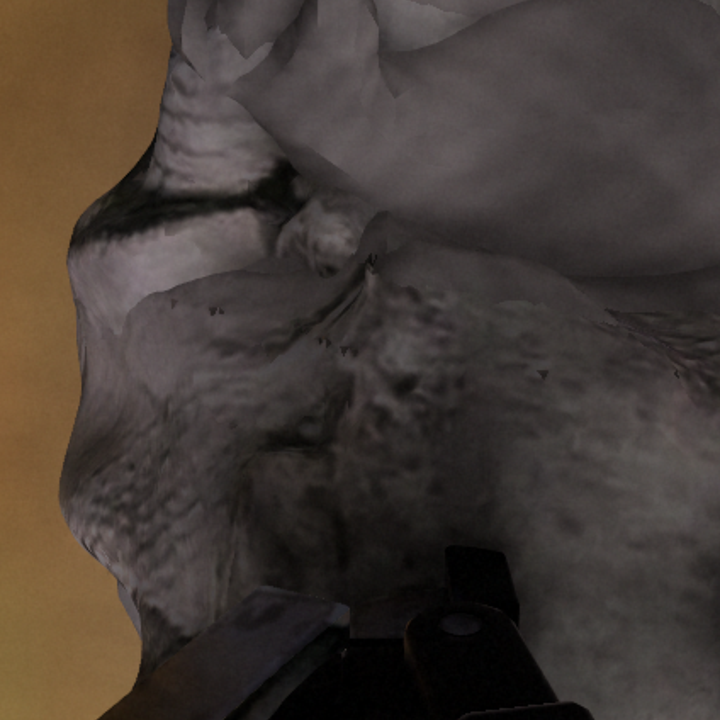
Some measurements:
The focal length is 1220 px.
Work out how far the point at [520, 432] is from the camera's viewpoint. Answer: Approximately 14.3 centimeters.
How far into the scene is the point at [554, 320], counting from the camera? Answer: The point at [554, 320] sits about 15.2 centimeters away.
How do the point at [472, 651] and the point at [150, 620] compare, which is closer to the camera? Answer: The point at [472, 651] is in front.
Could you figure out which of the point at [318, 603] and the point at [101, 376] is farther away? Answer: That would be the point at [101, 376].
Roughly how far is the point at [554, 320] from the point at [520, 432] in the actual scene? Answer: Looks like 1.7 centimeters.
